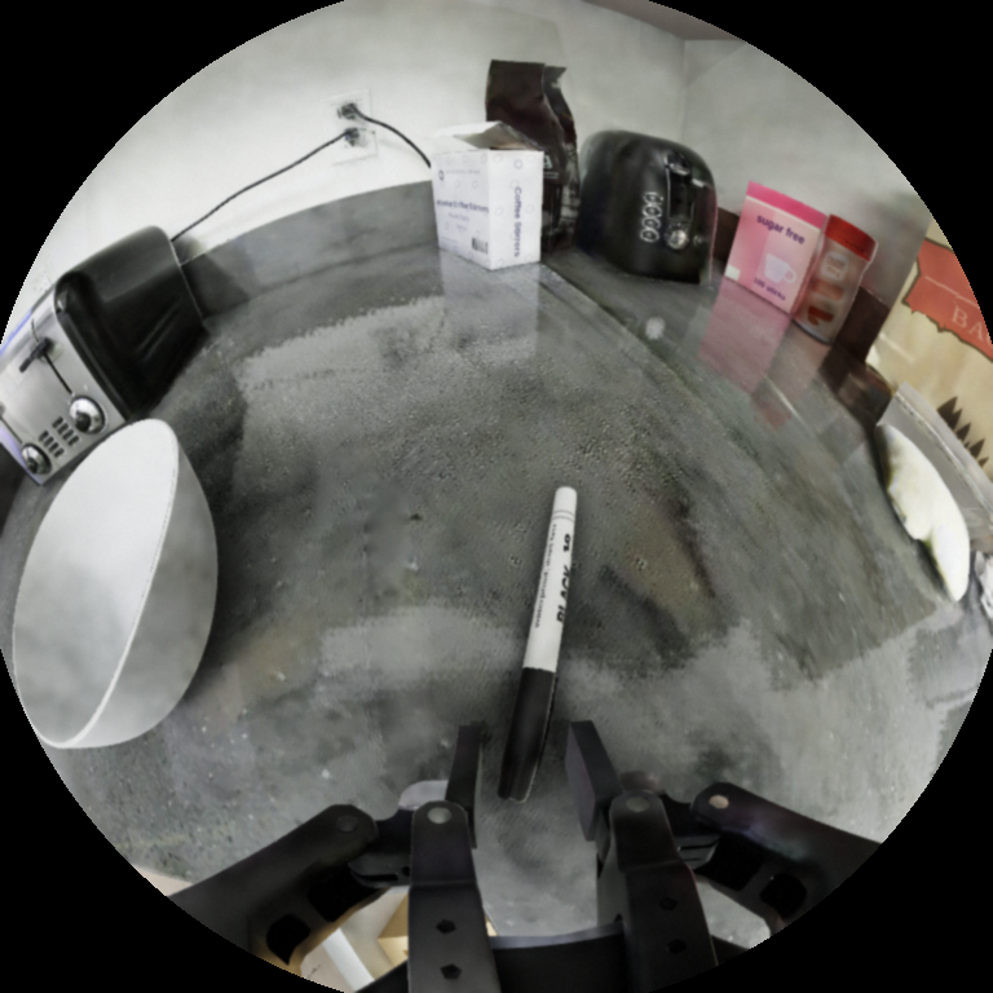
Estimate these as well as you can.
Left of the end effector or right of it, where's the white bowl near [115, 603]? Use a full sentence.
To center on the white bowl near [115, 603], the arm must translate left.
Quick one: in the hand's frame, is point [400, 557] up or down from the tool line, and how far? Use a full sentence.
For the arm to point straight at point [400, 557], its up/down shift in the end effector's frame is 5.7 cm up.
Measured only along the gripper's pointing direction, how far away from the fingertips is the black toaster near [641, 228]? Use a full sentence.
Measured along the approach axis, the fingertips are short of the black toaster near [641, 228] by 18.0 cm.
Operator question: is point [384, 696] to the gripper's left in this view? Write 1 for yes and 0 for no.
1
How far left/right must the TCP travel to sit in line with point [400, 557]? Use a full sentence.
The off-center distance of point [400, 557] from the gripper centerline is 5.2 cm left.
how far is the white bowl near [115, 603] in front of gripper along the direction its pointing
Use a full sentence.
The forward distance from the fingertips along the gripper's pointing direction to the white bowl near [115, 603] is 2.8 cm.
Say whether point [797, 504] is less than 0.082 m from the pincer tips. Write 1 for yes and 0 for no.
0
